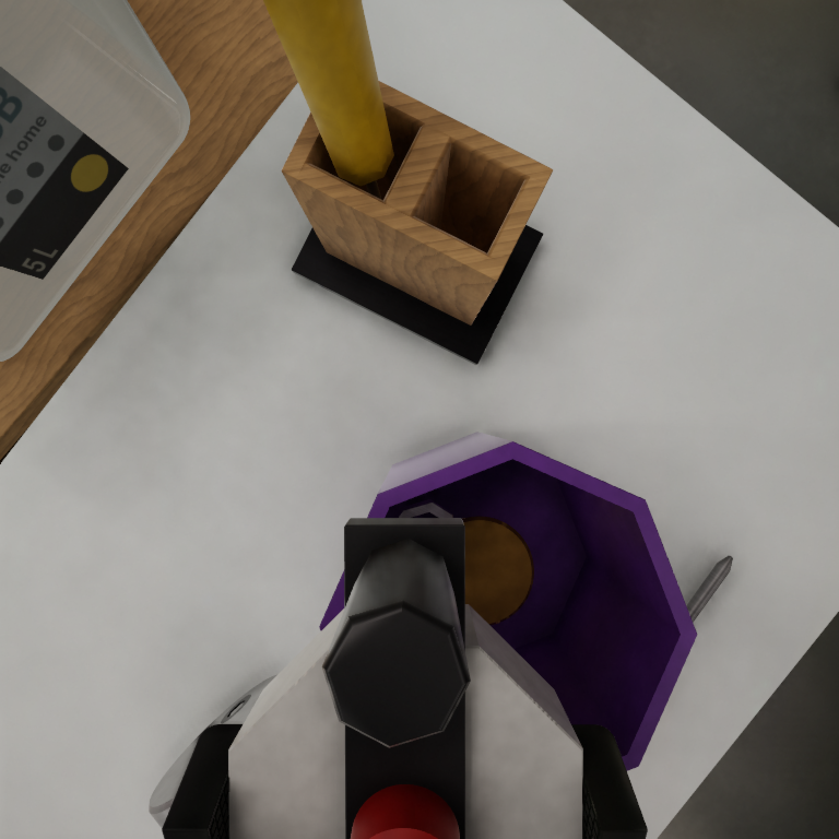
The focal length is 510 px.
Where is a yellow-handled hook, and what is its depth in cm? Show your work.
Position in the image: (340, 102)
Endpoints: (308, 106), (377, 76)
Size in pixels = √((377 − 308)² + (106 − 76)²) = 75 px
True size ≈ 1.6 cm
Depth = focal length × true size ÷ size in pixels = 510 × 1.6 ÷ 75 = 10.9 cm
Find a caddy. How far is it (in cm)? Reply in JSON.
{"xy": [435, 215], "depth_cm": 16.5}
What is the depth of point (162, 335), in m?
0.201
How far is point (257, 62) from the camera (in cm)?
22.2
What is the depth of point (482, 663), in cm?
8.8
